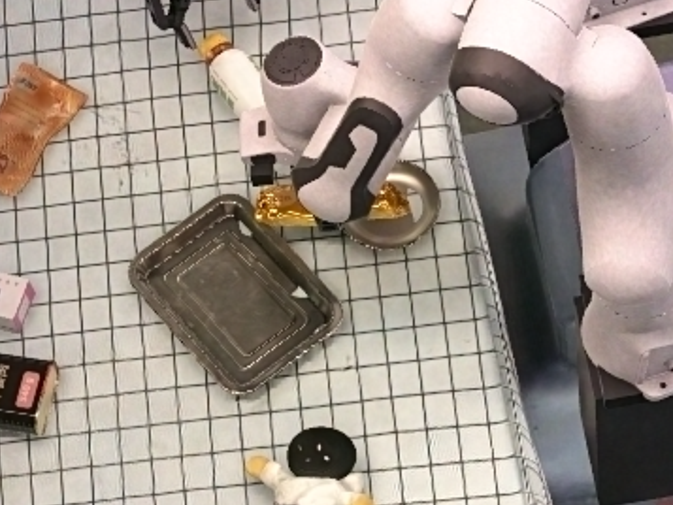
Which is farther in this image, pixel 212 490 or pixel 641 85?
pixel 212 490

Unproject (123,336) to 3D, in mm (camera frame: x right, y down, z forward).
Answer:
(-260, 103, 3743)

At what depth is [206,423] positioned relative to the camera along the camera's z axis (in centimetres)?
367.8

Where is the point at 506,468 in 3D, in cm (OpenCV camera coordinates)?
(20.1, 25.5, 361.4)

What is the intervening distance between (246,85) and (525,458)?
59.9 cm

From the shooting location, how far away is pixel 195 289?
376.3 centimetres

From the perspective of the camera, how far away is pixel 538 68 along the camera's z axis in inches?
120.89

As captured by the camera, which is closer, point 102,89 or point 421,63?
point 421,63

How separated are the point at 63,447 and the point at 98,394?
0.262 feet

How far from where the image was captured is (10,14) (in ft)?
13.05

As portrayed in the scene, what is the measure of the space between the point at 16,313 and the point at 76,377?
4.23 inches

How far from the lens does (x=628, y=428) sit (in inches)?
147.05

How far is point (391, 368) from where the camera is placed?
3688 mm

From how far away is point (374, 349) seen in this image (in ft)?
12.15

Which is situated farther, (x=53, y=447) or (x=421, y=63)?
(x=53, y=447)

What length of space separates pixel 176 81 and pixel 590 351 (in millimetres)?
664

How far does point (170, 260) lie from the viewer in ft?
12.42
